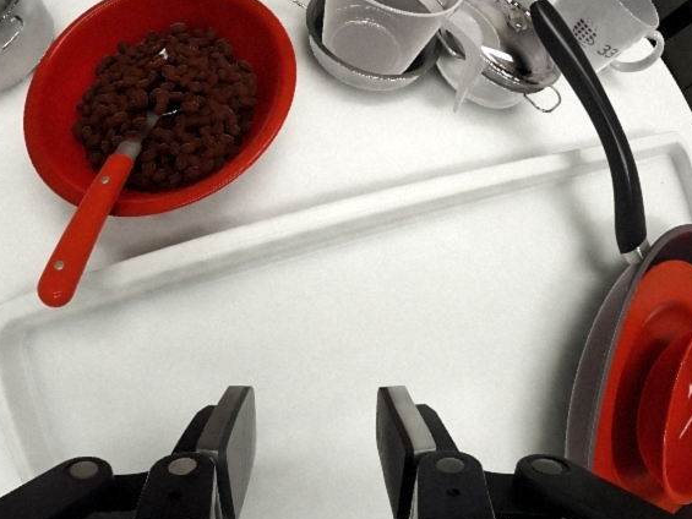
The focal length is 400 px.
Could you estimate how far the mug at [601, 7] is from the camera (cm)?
The camera is 24.5 centimeters from the mug at [601, 7].
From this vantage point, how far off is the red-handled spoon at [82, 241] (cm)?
Looks like 14.6 centimeters.
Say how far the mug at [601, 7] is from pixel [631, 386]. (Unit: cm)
Estimated: 31.9 centimeters.
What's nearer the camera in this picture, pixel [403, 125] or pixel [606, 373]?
Pixel [606, 373], it seems.
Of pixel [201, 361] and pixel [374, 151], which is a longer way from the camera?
Pixel [374, 151] lies farther out.
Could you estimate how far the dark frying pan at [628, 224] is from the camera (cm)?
Approximately 23.3 centimeters.
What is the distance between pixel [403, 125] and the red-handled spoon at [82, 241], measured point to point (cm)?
Around 21.8 centimeters.
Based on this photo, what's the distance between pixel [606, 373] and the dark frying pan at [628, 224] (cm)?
Around 10.4 centimeters, point to point.
